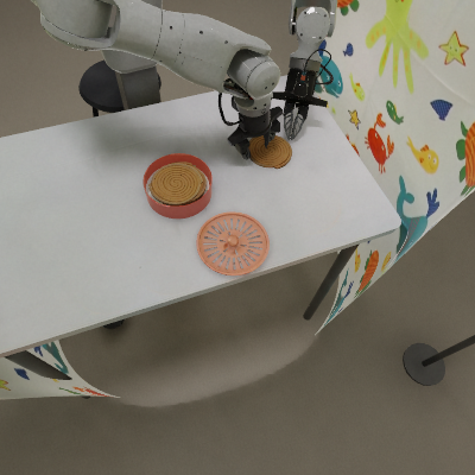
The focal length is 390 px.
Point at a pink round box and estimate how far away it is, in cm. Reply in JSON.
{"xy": [187, 209], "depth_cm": 86.4}
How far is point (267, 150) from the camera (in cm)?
101.0
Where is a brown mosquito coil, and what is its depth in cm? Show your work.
Location: (173, 185)
Edges: (154, 173), (197, 194)
Apparent size = sqrt((197 - 154)^2 + (194 - 173)^2) = 48 px
True size: about 11.7 cm
Depth = focal length * true size / apparent size = 390 * 11.7 / 48 = 95.1 cm
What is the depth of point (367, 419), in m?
1.39
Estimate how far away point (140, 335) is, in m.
1.49
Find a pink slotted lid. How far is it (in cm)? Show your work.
Location: (235, 244)
Edges: (196, 243), (269, 243)
Apparent size = 269 - 196 = 73 px
True size: about 16.3 cm
Depth = focal length * true size / apparent size = 390 * 16.3 / 73 = 87.1 cm
